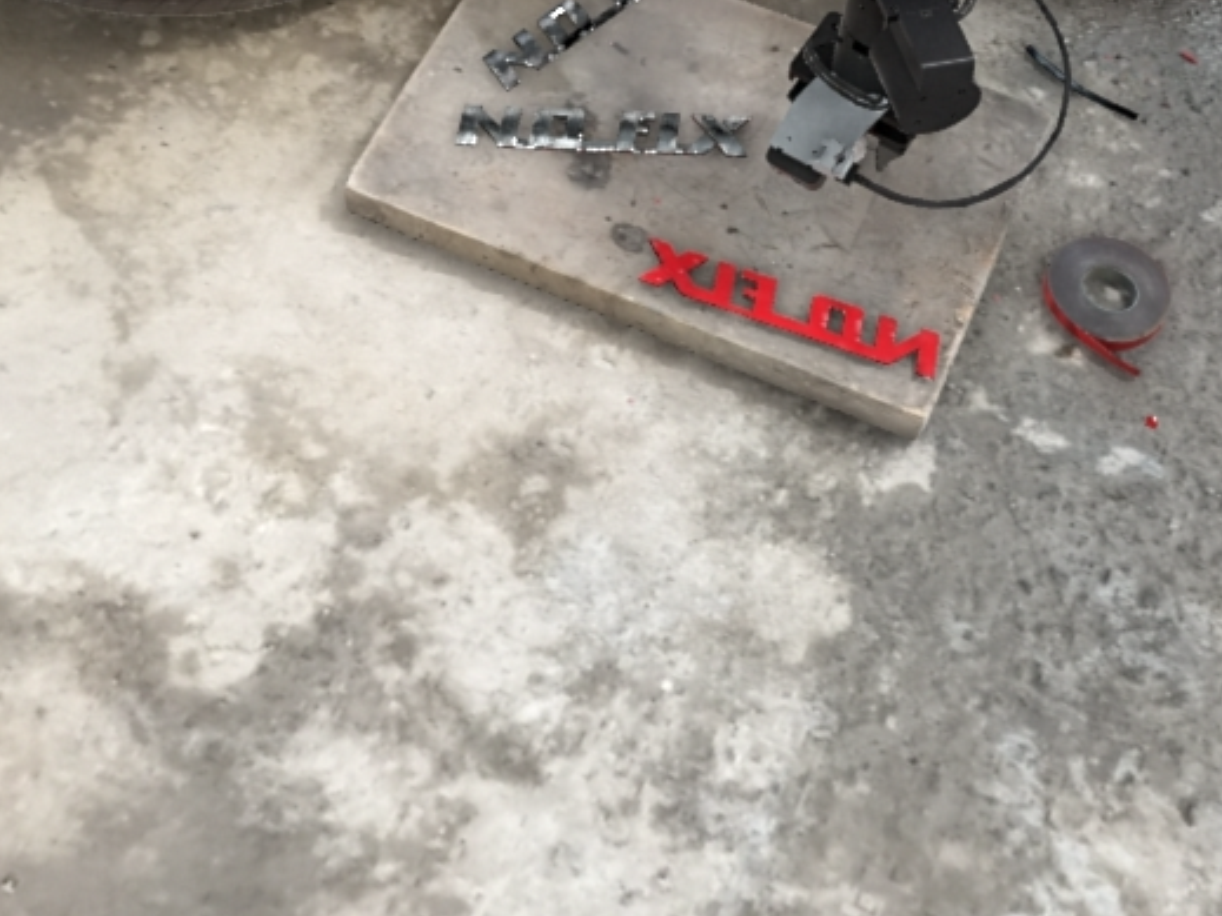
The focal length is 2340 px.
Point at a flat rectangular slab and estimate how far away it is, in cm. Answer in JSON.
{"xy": [738, 52], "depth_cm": 180.8}
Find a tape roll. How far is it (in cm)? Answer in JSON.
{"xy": [1110, 250], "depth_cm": 173.3}
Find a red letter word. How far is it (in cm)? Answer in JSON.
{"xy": [724, 290], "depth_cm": 168.0}
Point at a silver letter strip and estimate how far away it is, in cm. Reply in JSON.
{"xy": [538, 140], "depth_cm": 175.9}
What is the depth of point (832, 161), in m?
1.60
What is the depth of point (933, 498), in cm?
163.9
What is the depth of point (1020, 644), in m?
1.58
